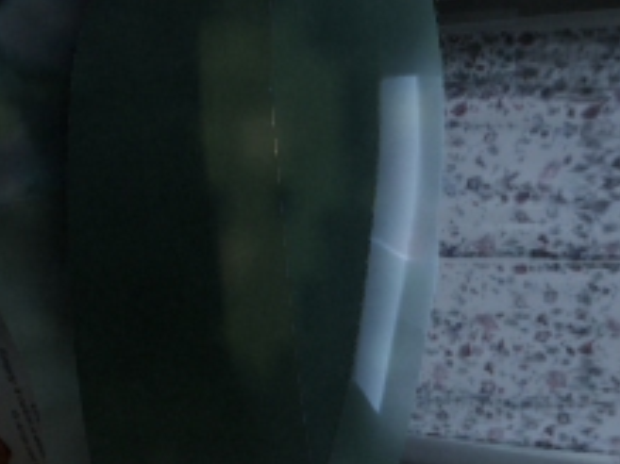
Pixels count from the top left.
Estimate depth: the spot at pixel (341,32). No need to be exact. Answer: about 10cm
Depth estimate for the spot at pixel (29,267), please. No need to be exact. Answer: about 8cm
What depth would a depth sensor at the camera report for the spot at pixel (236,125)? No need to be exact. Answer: about 8cm
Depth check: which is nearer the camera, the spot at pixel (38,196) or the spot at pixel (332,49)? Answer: the spot at pixel (38,196)
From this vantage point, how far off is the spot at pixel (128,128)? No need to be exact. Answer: about 7cm
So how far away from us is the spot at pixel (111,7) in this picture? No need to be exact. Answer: about 7cm
